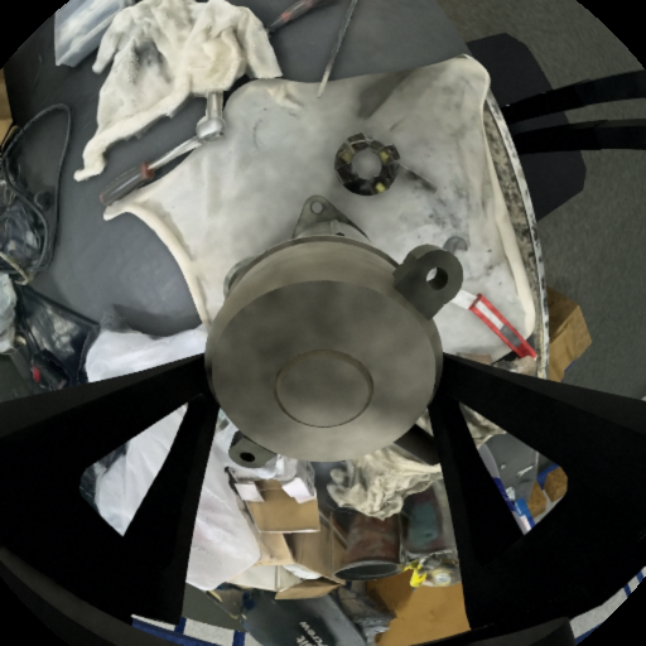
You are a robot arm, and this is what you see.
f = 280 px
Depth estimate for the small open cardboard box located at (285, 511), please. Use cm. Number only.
31.3
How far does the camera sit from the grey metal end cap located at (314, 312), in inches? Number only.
2.3
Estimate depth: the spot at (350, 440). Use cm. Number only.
7.6
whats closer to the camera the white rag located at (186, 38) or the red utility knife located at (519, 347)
white rag
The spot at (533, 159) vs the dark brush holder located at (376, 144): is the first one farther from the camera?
yes
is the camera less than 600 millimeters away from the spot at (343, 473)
yes
